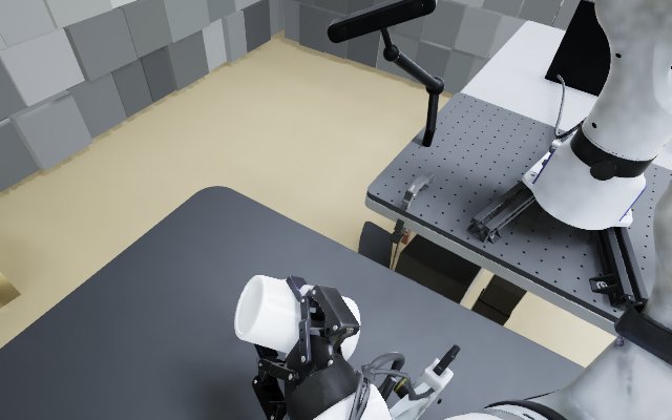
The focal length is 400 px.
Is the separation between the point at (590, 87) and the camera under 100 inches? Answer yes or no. yes
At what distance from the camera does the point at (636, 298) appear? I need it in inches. approx. 24.3 inches
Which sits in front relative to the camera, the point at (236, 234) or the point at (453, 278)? the point at (236, 234)
